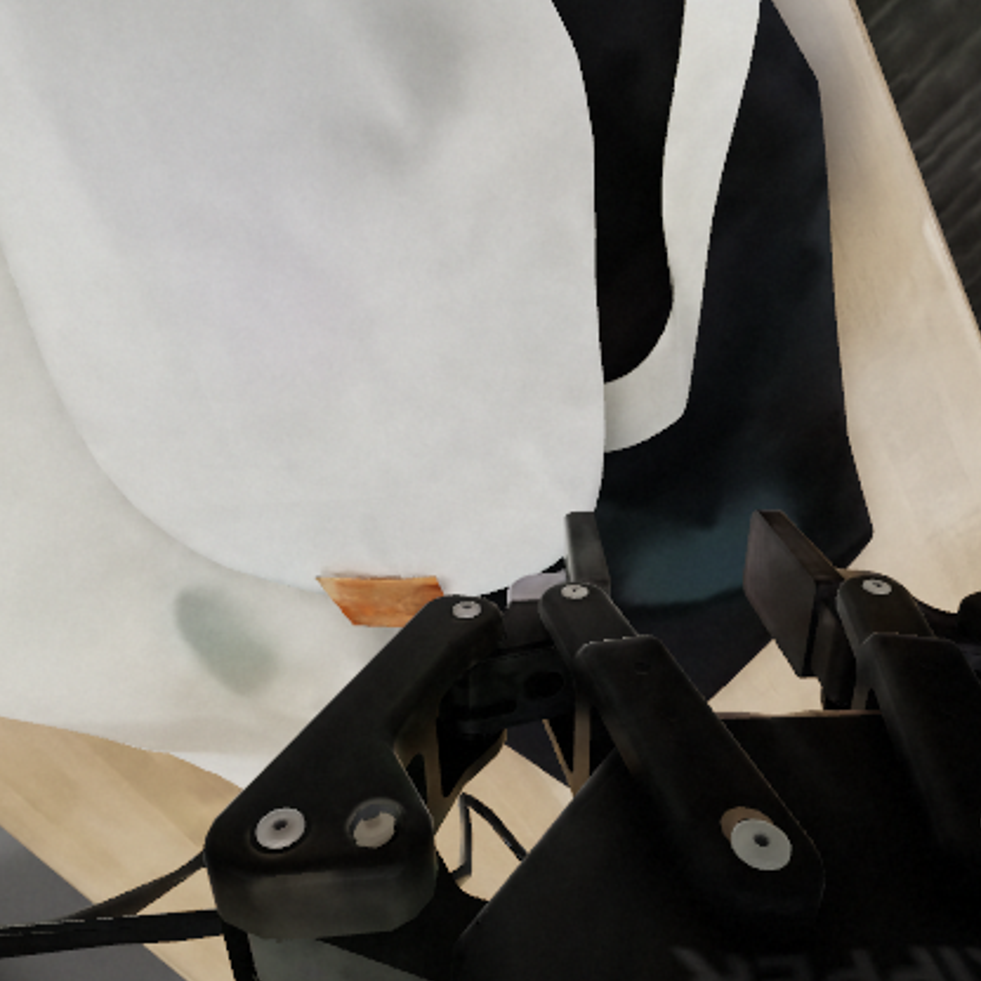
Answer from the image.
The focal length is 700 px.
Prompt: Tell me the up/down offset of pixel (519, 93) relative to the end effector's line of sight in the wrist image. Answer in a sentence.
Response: Offset is 10.7 cm up.

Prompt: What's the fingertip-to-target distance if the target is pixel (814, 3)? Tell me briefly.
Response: 22.4 cm, roughly.

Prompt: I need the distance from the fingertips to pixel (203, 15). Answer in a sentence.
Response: Distance is 19.6 cm.

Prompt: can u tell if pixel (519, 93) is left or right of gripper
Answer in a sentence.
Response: Pretty sure it's left.

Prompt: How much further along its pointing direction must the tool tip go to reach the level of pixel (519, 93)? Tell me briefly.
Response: 9.4 cm along the approach axis.

